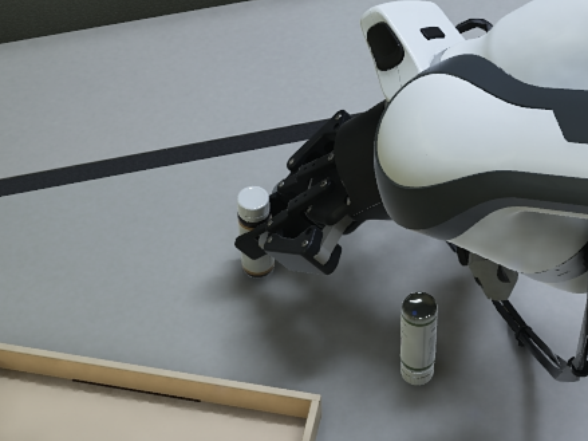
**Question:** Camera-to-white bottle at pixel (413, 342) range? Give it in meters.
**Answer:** Approximately 1.006m.

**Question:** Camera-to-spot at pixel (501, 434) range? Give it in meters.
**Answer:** Approximately 1.018m.

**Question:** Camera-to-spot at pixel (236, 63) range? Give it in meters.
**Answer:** Approximately 1.260m.

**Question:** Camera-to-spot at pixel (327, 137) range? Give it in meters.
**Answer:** Approximately 1.065m.

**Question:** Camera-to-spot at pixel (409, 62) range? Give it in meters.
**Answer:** Approximately 0.934m.

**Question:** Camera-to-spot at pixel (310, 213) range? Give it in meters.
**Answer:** Approximately 1.019m.

